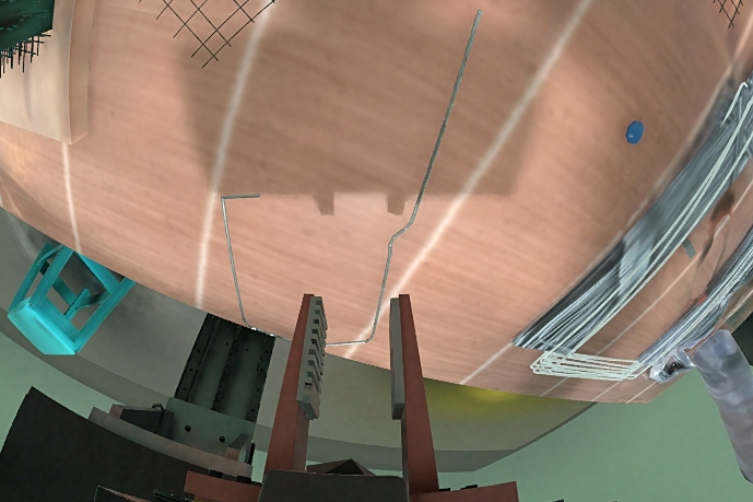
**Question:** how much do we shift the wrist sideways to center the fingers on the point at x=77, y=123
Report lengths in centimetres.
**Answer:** left 14.9 cm

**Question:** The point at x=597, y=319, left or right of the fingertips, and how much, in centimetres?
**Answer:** right 17.8 cm

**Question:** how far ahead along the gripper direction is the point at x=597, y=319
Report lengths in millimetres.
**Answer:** approximately 39 mm

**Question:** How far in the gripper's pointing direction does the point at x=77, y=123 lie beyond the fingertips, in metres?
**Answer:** approximately 0.052 m

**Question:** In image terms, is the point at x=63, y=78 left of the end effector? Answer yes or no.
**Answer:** yes

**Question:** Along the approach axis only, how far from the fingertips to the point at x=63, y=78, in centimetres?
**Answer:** approximately 4.8 cm

